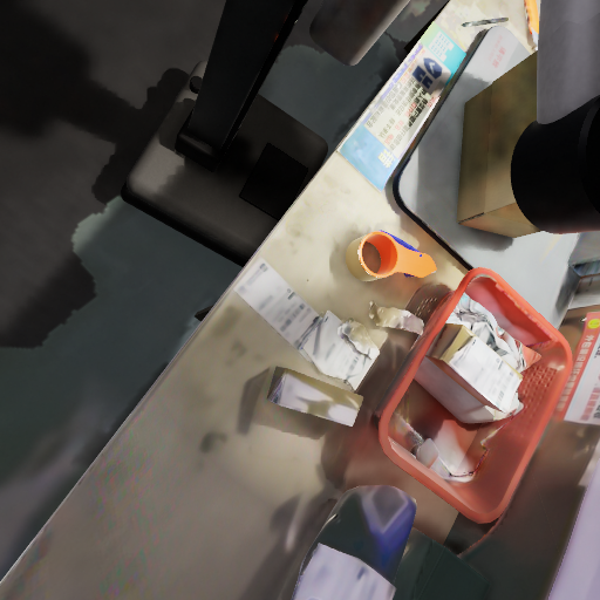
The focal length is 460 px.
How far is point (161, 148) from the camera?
4.190 feet

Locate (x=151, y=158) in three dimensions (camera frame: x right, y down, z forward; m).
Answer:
(-0.407, -0.388, 1.266)

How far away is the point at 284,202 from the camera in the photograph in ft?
4.551

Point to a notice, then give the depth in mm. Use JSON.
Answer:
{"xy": [422, 82], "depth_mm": 935}

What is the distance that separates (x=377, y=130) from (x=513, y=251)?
0.372 m

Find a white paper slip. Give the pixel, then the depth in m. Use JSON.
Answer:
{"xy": [264, 294], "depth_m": 0.775}

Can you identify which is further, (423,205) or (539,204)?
(423,205)

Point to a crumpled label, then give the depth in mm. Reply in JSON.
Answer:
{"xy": [343, 356], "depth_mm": 813}

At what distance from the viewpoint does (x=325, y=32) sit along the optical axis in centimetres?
68.7

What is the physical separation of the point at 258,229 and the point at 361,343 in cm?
65.7

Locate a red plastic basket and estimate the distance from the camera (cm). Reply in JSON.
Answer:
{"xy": [481, 464], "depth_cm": 85.3}

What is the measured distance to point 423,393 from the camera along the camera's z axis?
34.00 inches

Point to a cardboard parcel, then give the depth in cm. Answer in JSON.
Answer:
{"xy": [328, 402], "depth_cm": 73.6}

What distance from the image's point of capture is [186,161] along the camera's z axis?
130.0 centimetres

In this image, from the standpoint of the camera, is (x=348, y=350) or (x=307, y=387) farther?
(x=348, y=350)

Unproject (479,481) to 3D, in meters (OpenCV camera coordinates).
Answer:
(0.325, 0.328, 0.834)

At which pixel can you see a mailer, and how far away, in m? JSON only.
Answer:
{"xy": [368, 558], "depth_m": 0.677}

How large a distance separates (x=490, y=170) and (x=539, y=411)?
1.482ft

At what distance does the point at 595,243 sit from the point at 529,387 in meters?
0.340

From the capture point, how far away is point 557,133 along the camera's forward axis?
0.953 feet

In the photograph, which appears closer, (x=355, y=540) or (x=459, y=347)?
(x=355, y=540)

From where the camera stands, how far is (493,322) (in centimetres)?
88.6

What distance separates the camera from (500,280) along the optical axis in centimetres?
84.0
